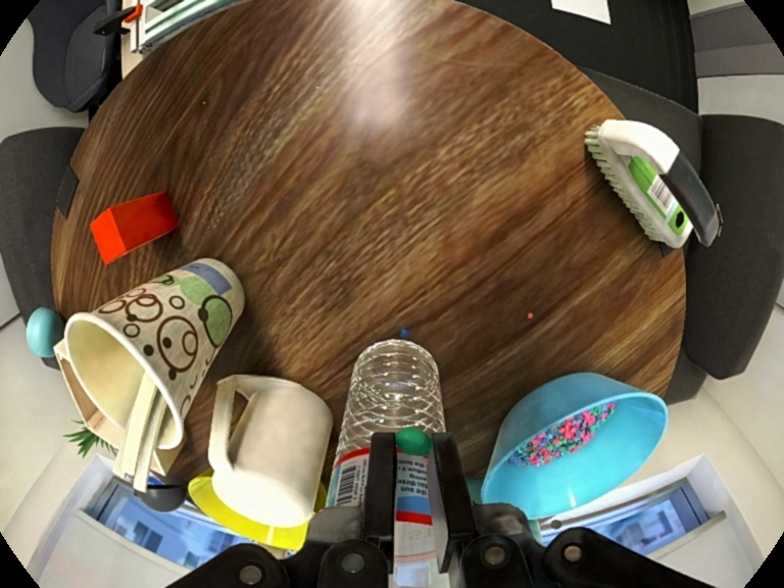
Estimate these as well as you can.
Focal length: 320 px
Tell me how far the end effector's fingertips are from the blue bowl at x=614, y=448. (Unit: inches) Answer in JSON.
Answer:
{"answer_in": 11.2}
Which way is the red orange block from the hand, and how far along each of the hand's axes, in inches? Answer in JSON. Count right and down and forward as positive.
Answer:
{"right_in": -6.6, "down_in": -3.2, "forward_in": 4.2}
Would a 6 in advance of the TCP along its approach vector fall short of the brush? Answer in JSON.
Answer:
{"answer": false}
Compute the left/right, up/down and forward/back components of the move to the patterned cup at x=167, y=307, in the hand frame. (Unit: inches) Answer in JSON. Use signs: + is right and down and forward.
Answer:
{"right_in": -4.8, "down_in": -1.1, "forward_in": 2.2}
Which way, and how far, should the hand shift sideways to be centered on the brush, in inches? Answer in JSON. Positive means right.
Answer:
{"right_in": 5.5}
